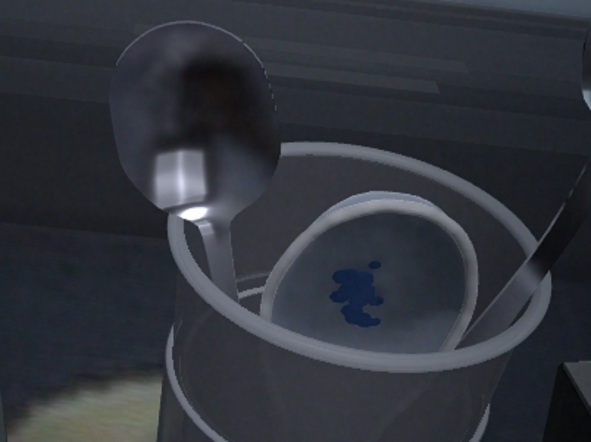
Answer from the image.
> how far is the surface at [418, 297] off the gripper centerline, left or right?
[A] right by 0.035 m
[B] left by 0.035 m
A
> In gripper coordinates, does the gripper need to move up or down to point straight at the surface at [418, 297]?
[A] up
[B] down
B
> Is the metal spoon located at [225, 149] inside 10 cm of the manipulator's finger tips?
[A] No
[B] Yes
B
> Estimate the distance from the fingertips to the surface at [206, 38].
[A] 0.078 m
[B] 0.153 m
A
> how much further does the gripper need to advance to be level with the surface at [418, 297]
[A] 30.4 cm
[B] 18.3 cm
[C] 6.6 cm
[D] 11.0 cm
C
